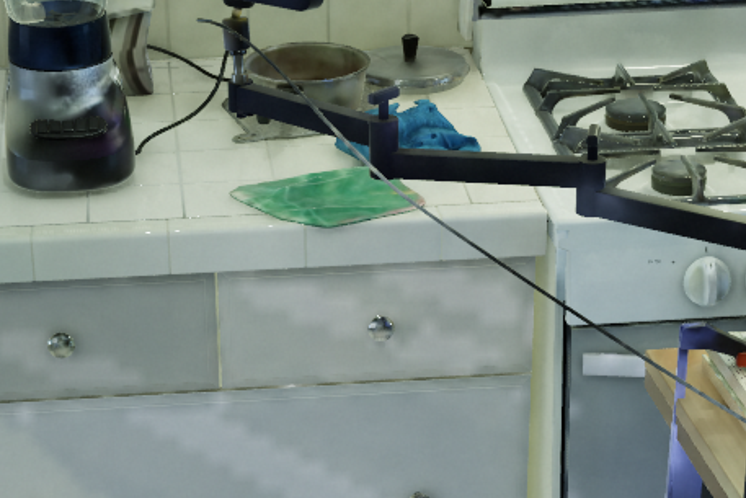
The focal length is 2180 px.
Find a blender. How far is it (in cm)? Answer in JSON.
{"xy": [51, 110], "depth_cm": 255.8}
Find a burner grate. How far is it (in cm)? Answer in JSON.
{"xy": [550, 87], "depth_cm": 290.3}
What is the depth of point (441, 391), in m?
2.62
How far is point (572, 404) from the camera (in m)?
2.56
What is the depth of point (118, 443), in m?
2.61
